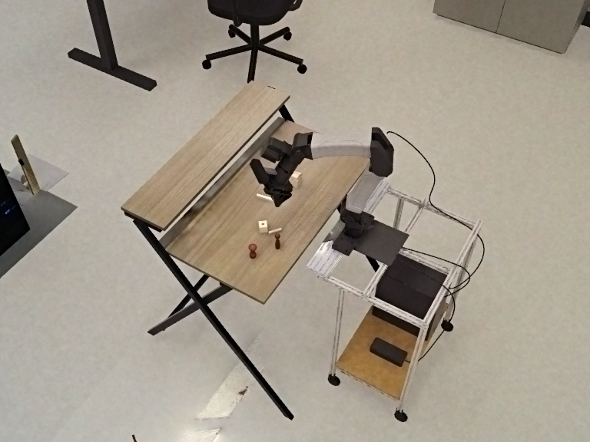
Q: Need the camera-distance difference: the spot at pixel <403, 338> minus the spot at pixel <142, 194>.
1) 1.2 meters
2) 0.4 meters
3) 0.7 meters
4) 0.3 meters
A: 2
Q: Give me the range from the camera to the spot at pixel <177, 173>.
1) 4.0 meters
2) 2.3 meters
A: 2
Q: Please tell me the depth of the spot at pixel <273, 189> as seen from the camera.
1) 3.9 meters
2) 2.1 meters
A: 2
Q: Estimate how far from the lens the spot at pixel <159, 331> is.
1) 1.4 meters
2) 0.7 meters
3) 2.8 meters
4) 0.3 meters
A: 3
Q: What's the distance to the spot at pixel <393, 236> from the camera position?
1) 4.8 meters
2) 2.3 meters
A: 2
